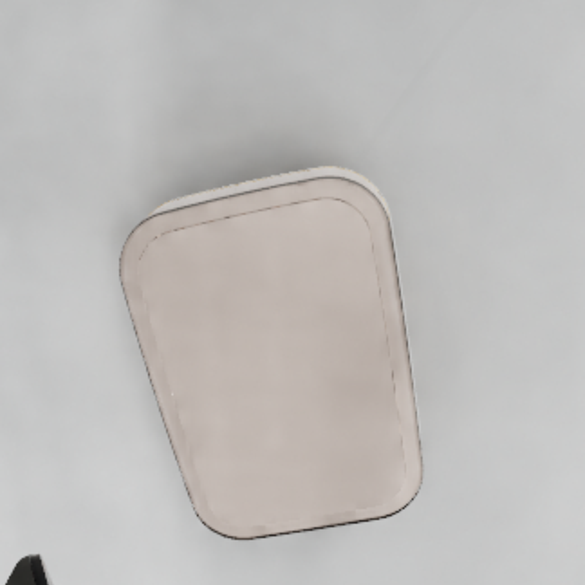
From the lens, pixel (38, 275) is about 24.1 cm away.
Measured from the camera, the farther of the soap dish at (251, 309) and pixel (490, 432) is pixel (490, 432).
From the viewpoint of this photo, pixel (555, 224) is 22.9 cm away.
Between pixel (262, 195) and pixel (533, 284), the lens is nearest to pixel (262, 195).
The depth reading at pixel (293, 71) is 22.0 cm.
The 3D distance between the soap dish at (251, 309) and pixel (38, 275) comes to 11.5 cm.
